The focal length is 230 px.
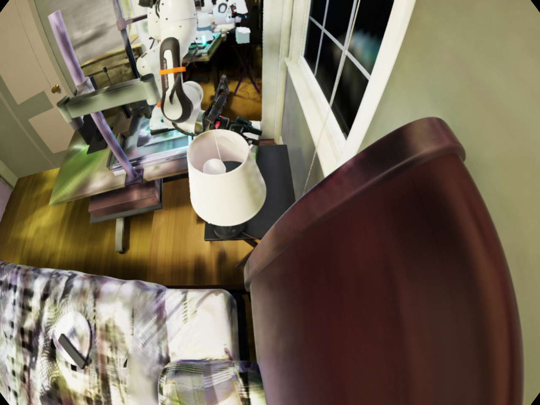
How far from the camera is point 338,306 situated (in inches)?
11.42

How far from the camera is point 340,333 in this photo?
0.272 metres

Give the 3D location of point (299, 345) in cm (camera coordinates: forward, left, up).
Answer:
(35.0, -5.3, -25.7)

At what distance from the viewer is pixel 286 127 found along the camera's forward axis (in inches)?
64.57

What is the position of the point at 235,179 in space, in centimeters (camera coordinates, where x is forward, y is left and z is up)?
(48.7, 7.5, 5.1)

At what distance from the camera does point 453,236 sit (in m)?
0.191

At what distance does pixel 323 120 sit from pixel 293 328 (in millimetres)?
817

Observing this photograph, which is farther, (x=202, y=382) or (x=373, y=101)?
(x=202, y=382)

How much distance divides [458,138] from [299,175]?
1.121 metres

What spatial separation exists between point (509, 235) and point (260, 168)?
36.30 inches

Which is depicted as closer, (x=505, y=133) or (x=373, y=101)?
(x=505, y=133)

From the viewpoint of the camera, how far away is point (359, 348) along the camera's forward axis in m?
0.239

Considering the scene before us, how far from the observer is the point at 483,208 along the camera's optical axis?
0.600 ft

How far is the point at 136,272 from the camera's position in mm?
1352

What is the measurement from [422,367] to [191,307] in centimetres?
74.5

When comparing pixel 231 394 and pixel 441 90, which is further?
pixel 231 394

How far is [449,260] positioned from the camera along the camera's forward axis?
186mm
